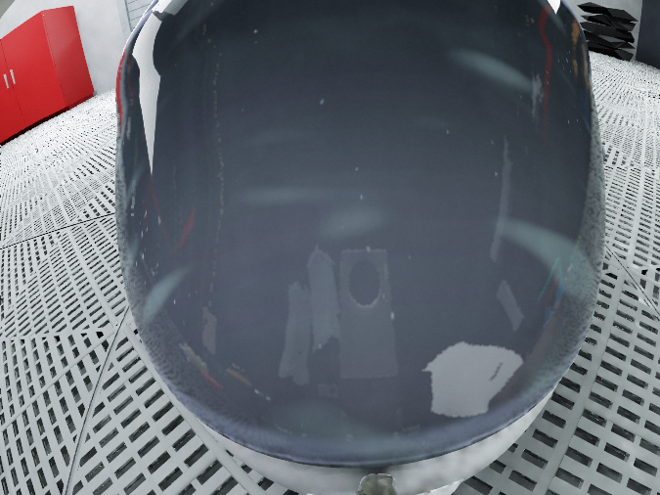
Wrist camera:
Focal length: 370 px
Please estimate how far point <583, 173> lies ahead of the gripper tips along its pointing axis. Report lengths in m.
0.039
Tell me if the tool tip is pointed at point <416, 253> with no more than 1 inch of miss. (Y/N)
N
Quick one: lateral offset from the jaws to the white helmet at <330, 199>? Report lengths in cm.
1.0 left
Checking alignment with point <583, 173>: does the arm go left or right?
right
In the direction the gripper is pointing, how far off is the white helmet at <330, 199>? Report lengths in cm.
1.7
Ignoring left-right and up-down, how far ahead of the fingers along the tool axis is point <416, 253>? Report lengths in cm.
1.3
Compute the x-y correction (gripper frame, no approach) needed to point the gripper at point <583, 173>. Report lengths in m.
0.063 right and 0.080 up
